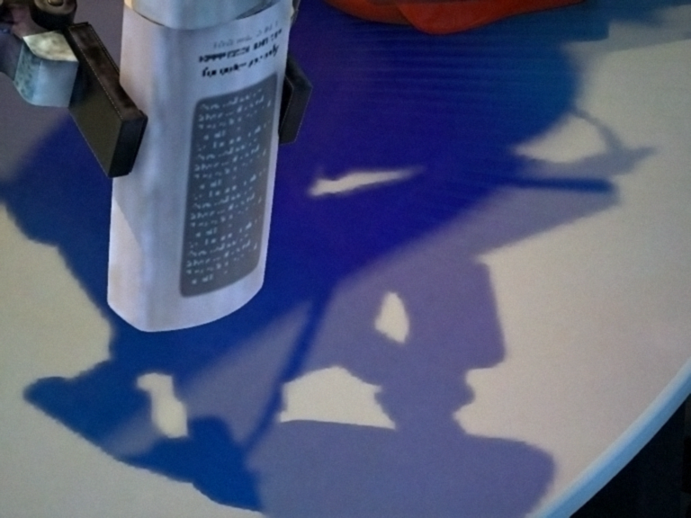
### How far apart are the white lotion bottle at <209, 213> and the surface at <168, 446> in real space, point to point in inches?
Approximately 3.6 in

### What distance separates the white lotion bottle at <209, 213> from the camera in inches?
Approximately 27.6 in

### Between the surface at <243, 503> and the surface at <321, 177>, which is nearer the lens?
The surface at <243, 503>

